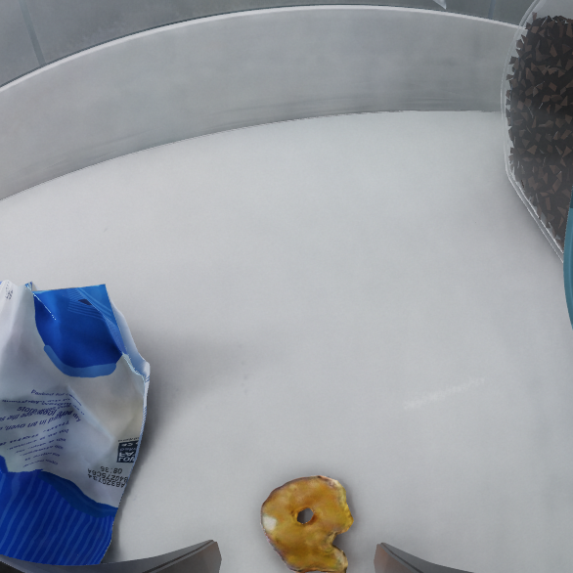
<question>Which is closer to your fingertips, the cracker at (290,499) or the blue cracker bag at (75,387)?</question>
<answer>The cracker</answer>
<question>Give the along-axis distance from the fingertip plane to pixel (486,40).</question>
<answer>23.1 centimetres</answer>
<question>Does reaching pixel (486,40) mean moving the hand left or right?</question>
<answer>Right</answer>
